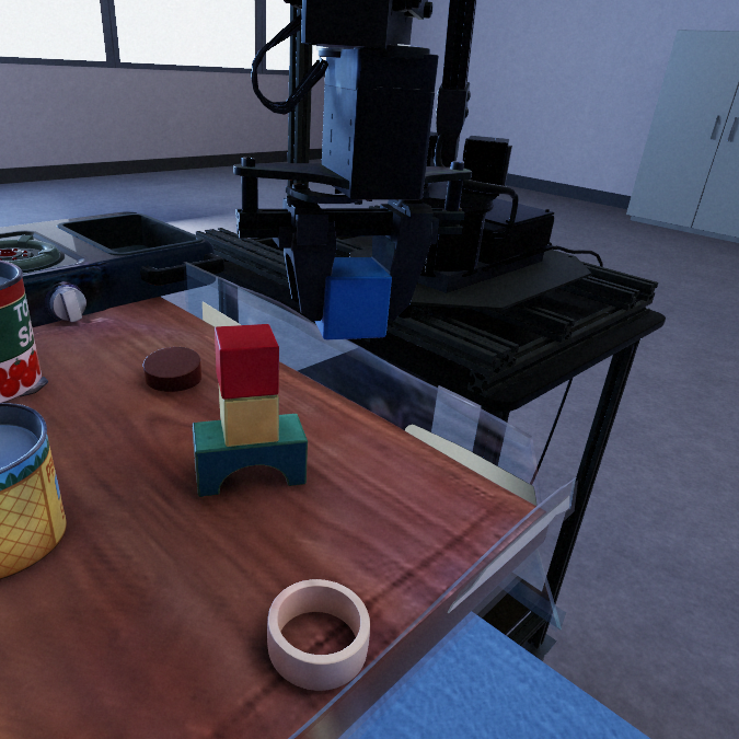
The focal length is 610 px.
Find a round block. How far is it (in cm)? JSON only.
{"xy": [186, 361], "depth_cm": 44.1}
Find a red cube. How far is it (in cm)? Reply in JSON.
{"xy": [245, 368], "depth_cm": 30.5}
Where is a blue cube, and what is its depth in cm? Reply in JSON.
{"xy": [355, 284], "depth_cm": 26.1}
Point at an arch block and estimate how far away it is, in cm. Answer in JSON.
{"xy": [293, 458], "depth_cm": 33.7}
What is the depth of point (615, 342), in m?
0.646
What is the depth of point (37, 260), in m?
0.528
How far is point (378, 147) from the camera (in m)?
0.214
